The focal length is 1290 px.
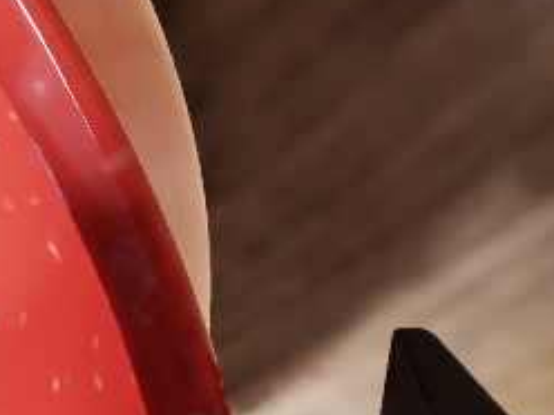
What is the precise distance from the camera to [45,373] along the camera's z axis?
0.513 feet

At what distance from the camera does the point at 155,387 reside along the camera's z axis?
8.2 centimetres

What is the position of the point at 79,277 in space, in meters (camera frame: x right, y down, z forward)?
(-0.023, 0.008, 0.150)

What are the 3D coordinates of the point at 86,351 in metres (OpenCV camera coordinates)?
(-0.022, 0.017, 0.150)

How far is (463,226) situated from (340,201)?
0.044 feet

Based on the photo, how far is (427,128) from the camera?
0.131 metres

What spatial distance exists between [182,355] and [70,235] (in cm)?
7.3

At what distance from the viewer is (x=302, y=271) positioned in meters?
0.148

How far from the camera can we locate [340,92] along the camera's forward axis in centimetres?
13.2

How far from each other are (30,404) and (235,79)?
0.051 meters

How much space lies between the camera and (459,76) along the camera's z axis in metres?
0.126

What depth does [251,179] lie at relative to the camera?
14.3cm

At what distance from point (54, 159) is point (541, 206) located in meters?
0.069

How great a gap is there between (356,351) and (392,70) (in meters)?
0.039

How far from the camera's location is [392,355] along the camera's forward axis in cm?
10.8

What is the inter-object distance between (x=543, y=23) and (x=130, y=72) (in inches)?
1.77

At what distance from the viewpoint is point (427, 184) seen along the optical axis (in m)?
0.135

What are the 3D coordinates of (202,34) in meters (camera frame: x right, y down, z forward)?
(-0.008, -0.018, 0.134)
